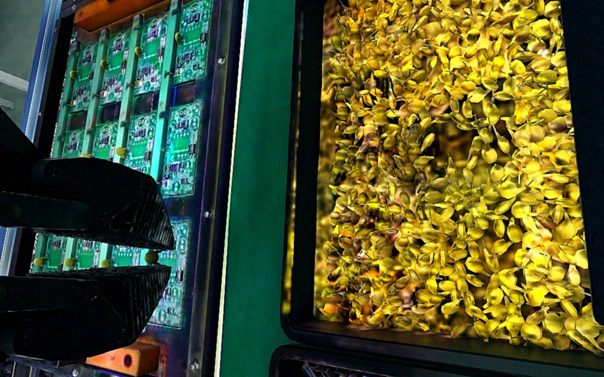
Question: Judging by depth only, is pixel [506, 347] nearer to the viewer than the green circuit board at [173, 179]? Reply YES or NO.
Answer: YES.

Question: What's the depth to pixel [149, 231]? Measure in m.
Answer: Around 0.155 meters.

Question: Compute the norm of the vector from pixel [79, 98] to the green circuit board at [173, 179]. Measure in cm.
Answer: Around 15.9 centimeters.

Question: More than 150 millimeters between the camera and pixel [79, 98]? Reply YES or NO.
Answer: YES.

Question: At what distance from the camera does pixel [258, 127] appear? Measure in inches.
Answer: Around 8.6 inches.

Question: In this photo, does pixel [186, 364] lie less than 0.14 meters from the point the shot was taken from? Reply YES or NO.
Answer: NO.

